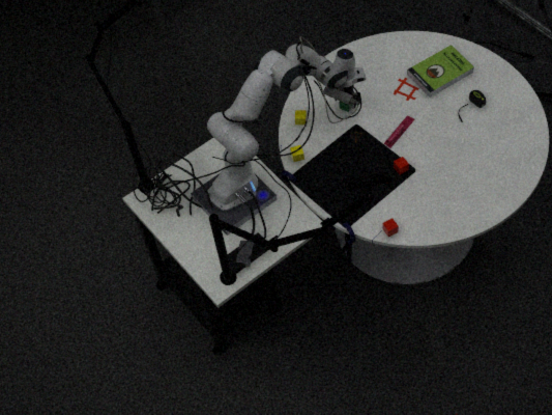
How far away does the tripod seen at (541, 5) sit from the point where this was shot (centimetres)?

523 cm

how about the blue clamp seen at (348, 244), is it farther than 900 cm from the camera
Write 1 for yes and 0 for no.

0

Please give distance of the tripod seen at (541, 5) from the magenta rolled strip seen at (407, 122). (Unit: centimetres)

137 cm

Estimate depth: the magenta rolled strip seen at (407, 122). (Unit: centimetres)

440 cm

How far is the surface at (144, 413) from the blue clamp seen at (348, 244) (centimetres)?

130 cm

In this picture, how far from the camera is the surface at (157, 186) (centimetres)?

428 cm

